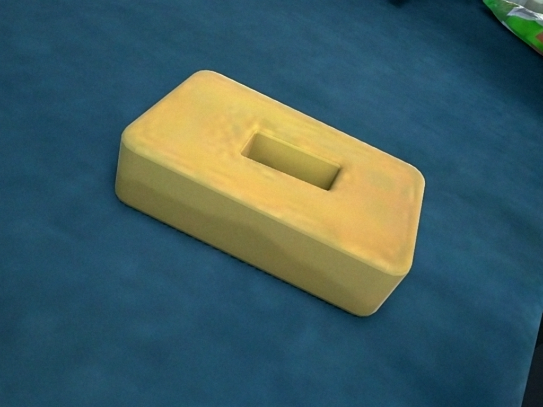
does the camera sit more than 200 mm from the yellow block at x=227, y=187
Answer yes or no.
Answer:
no
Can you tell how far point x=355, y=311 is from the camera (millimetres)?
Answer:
174
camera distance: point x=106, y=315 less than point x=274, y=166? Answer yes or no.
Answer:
yes
